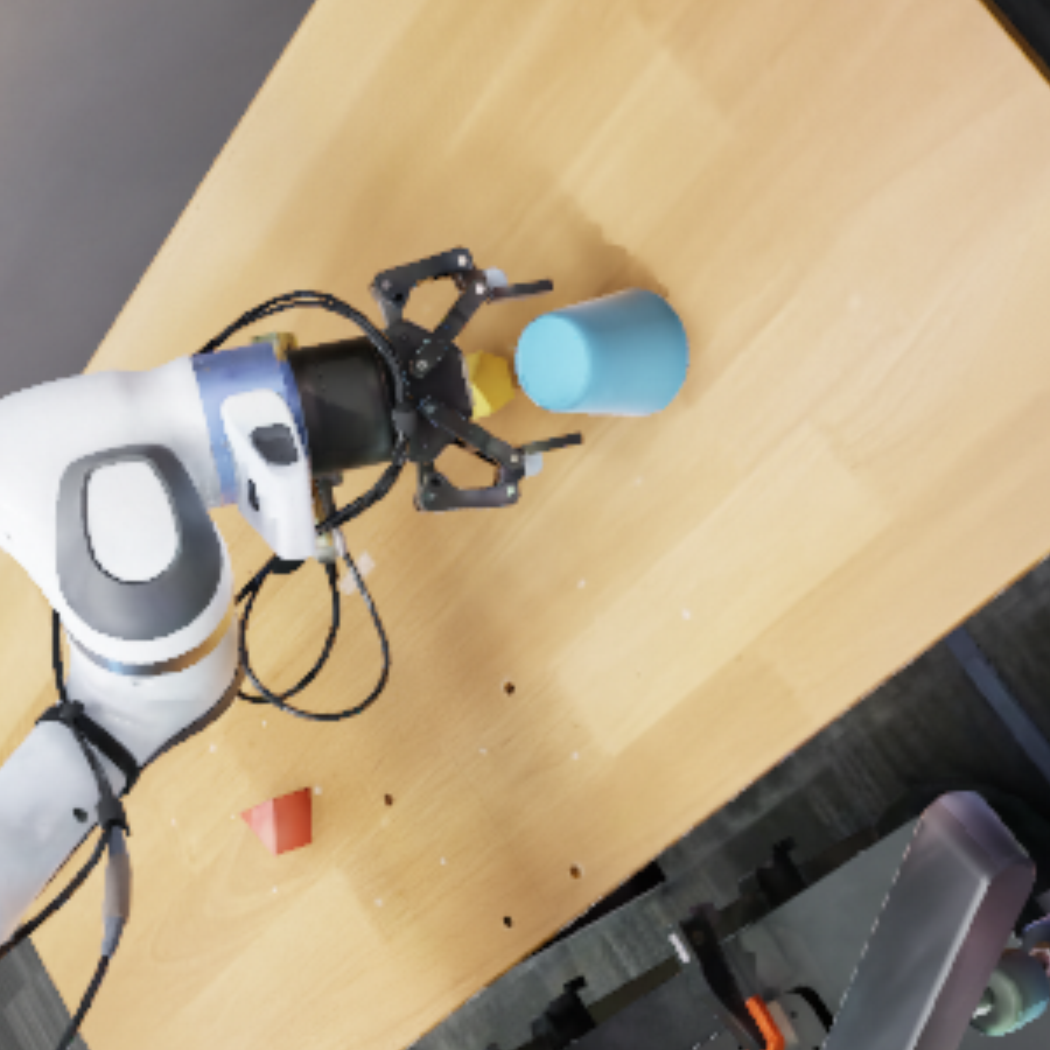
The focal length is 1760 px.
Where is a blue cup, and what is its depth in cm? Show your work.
Position in the image: (635, 327)
Endpoints: (522, 384), (685, 338)
Apparent span = √((685 - 522)² + (384 - 338)²) = 169 px
Actual span ≈ 10.4 cm
Depth = focal length × actual span / apparent span = 1760 × 10.4 / 169 = 108.3 cm
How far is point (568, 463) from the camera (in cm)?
113.8
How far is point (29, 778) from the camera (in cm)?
98.0
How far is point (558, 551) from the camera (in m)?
1.157
